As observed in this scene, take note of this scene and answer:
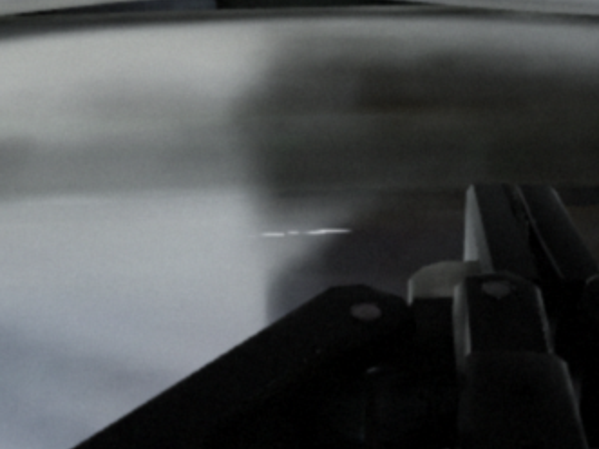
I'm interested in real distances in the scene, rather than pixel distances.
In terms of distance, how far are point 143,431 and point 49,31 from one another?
20.1 cm

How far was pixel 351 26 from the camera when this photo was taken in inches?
10.62

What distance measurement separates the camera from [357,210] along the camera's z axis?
0.830 ft

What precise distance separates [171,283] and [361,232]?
0.053 meters

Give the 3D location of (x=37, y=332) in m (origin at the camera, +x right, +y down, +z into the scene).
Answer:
(-0.071, 0.029, 0.267)

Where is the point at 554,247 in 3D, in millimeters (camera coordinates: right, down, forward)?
(40, 4, 143)

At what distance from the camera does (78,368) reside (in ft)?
0.890

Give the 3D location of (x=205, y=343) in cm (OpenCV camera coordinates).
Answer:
(-2.6, 3.3, 26.5)

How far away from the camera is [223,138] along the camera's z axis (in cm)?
26.8

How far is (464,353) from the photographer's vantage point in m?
0.112

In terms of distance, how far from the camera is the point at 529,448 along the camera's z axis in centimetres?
9.0

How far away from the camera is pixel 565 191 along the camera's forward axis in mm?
250

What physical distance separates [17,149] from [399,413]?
7.16 inches

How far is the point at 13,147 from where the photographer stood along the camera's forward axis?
0.895 feet

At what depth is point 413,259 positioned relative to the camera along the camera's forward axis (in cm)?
25.2
